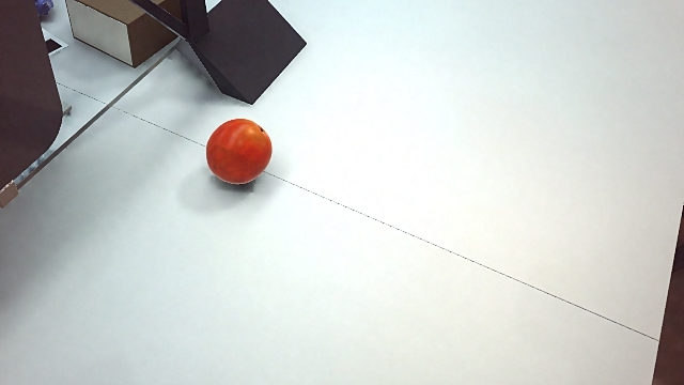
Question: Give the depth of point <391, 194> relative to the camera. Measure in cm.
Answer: ~84 cm

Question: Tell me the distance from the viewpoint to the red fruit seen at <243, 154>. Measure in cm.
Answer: ~78 cm

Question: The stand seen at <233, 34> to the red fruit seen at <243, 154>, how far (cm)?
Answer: ~23 cm

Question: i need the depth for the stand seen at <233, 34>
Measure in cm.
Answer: ~93 cm

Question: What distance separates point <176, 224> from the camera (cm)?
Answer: ~78 cm

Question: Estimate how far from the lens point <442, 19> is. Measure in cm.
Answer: ~110 cm

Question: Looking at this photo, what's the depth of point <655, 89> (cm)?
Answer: ~103 cm

